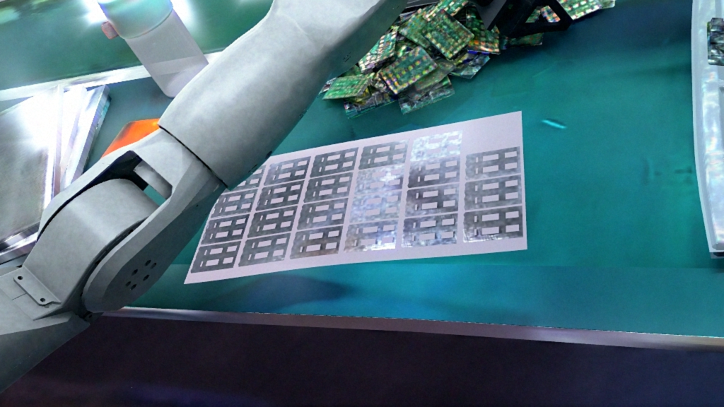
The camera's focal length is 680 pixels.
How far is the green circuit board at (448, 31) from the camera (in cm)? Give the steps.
Actual size ≈ 4.0 cm
Opposite edges: (435, 47), (458, 21)
Apparent size = √((458 − 435)² + (47 − 21)²) = 35 px
Depth = focal length × actual size ÷ apparent size = 680 × 4.0 ÷ 35 = 77.7 cm
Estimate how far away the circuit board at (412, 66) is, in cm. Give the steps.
Actual size ≈ 6.4 cm
Opposite edges: (385, 85), (429, 55)
Apparent size = √((429 − 385)² + (85 − 55)²) = 53 px
Depth = focal length × actual size ÷ apparent size = 680 × 6.4 ÷ 53 = 82.1 cm
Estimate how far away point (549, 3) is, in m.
0.746
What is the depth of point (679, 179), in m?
0.590
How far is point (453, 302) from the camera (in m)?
0.593
